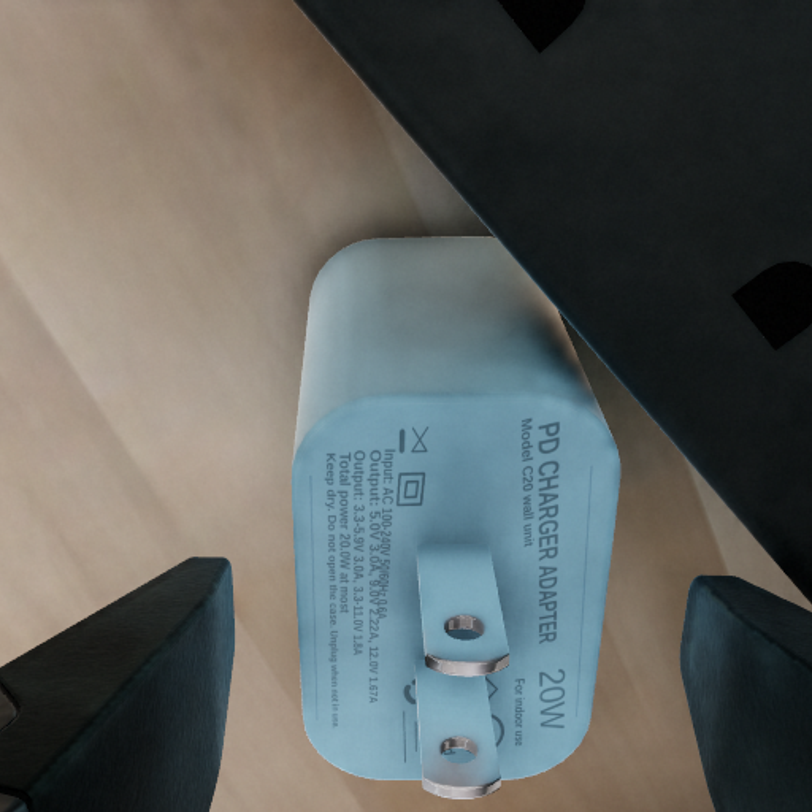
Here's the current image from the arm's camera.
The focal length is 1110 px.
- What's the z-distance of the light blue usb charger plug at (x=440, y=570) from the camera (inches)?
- 4in
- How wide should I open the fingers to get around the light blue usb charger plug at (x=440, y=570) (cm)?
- 3cm
